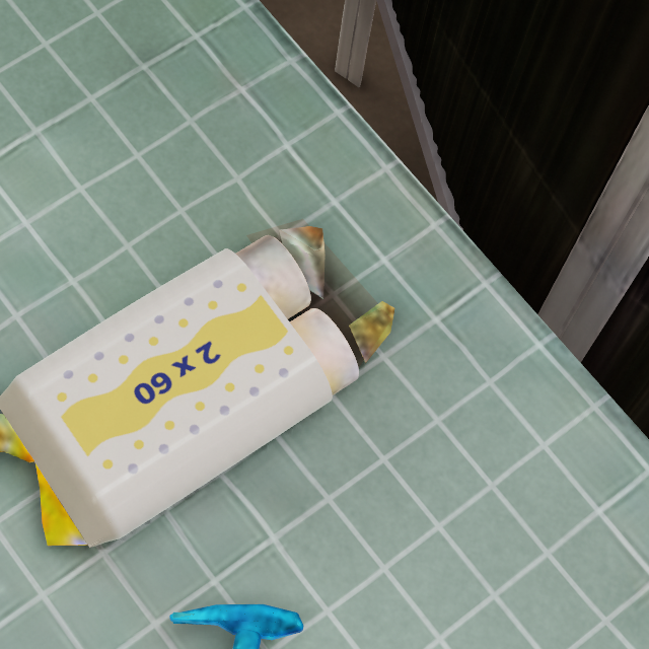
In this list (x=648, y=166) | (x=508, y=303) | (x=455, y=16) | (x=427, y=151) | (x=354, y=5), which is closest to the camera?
(x=508, y=303)

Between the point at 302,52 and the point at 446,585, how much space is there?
341 millimetres

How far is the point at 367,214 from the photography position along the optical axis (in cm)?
89.5

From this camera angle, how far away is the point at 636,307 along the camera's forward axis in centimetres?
113.0

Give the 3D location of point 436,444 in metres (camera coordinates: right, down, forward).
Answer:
(0.062, 0.066, 0.842)

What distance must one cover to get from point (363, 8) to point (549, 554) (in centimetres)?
95.2

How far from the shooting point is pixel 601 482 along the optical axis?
0.840m

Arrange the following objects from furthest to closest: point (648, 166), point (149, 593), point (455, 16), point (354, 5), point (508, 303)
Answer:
point (354, 5) → point (455, 16) → point (648, 166) → point (508, 303) → point (149, 593)

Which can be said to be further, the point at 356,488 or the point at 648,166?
the point at 648,166

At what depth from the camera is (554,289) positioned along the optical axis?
1202mm

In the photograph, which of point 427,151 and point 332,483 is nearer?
point 332,483

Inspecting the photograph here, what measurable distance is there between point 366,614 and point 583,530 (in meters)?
0.128

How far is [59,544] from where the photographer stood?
0.791 meters

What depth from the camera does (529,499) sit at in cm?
83.3

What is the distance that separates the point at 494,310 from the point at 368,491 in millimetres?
132

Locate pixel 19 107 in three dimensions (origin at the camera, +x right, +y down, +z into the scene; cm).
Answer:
(-18.2, -12.9, 90.7)

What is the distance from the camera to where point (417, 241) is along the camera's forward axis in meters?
0.890

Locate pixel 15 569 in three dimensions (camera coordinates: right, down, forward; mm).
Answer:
(-162, 128, 798)

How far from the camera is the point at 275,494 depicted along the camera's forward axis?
2.704 ft

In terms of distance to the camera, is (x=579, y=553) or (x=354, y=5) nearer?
(x=579, y=553)

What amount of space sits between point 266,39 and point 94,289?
197mm

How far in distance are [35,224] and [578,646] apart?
38.4 centimetres

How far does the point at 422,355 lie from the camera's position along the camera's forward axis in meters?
0.862
